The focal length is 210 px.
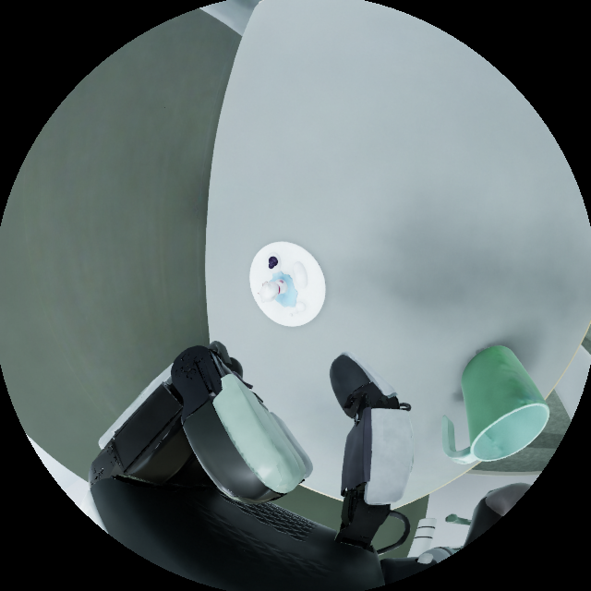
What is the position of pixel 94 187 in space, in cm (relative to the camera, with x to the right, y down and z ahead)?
(-35.9, -19.2, 21.2)

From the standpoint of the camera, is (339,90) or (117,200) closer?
(339,90)

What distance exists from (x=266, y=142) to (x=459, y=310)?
292 millimetres

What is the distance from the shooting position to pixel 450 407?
20.2cm

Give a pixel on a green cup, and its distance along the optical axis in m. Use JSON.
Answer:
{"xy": [491, 392], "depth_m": 0.112}

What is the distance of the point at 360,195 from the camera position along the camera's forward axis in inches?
7.30

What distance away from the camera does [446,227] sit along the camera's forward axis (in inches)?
6.16

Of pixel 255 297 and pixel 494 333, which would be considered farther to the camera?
pixel 255 297

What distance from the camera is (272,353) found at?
307mm

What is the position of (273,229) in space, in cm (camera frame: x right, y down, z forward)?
(-2.6, -7.9, 24.1)

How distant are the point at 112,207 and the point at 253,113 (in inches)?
12.13

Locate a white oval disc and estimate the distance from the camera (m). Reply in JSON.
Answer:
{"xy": [285, 298], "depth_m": 0.257}

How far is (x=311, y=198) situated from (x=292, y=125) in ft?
0.319

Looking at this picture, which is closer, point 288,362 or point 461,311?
point 461,311

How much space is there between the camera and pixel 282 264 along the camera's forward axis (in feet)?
0.807

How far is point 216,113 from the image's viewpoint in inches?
14.32

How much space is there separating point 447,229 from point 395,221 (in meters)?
0.054

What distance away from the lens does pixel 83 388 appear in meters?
0.262

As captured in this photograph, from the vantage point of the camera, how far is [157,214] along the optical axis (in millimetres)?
365
